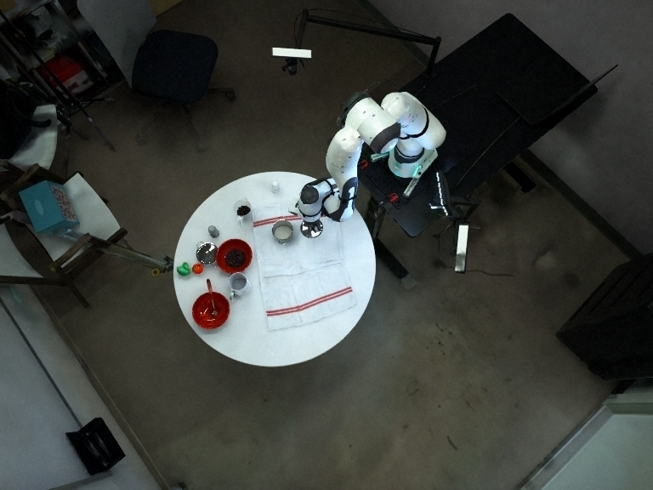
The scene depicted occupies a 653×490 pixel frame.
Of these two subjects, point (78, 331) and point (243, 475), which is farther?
point (78, 331)

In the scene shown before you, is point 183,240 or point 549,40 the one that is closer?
point 183,240

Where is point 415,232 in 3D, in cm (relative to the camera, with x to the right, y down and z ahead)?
(38.2, -5.3, 213.5)

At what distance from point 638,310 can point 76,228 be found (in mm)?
2734

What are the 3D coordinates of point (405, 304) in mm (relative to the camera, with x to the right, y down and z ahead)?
(468, 353, 2923)

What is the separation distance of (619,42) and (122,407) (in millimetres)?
3058

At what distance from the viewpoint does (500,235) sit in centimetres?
305.7

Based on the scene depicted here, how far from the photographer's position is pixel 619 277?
2651 mm

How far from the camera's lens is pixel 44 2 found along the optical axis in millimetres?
2628

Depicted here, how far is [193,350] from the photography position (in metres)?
2.843

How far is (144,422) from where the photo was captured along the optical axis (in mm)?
2723

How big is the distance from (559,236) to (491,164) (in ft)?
3.653

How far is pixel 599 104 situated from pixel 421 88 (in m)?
0.926

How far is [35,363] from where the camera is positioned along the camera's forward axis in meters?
2.246

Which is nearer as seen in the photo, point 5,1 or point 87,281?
point 5,1

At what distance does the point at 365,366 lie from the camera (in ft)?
9.230

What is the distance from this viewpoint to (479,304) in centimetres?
292.3
